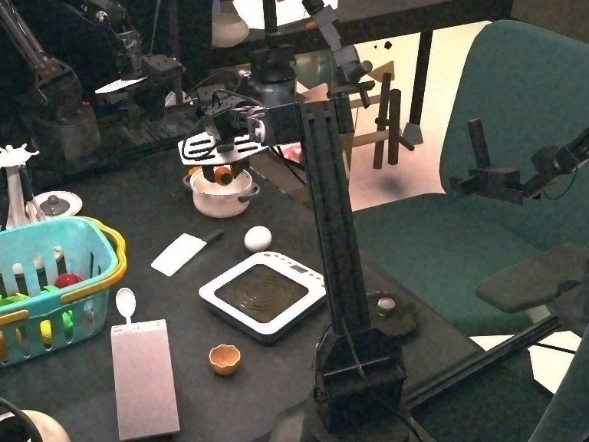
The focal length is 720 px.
| nearer the camera, the toy cooker @ column 271, row 280 or the toy knife block @ column 138, row 371 | the toy knife block |
| the toy basket @ column 34, row 240 camera range | 110.8 cm |
| depth to the point at column 148, row 252 | 127.1 cm |
| d_depth(the toy cleaver @ column 178, row 255, the point at column 338, row 258) | 46.6 cm |
| camera depth of the toy spoon @ column 122, row 298 | 96.8 cm |
| depth of the point at column 90, row 414 | 96.4 cm |
